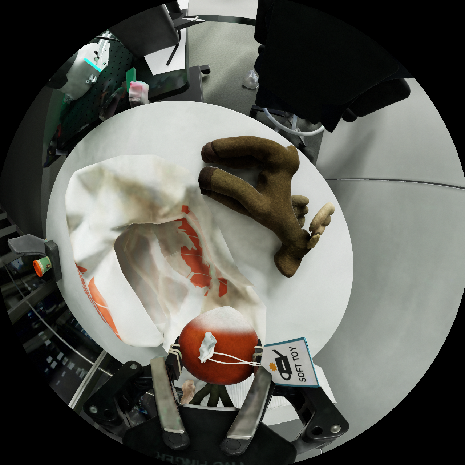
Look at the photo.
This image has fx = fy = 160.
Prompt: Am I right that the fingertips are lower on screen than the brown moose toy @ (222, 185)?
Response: yes

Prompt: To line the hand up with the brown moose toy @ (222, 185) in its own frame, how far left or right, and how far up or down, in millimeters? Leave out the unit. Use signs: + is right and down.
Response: [1, -152]

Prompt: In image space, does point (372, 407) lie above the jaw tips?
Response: no

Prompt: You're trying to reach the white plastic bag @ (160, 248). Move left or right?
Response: left

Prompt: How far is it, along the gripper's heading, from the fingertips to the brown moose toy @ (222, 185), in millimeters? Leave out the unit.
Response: 61

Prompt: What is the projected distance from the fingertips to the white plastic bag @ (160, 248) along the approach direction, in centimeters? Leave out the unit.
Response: 14.0

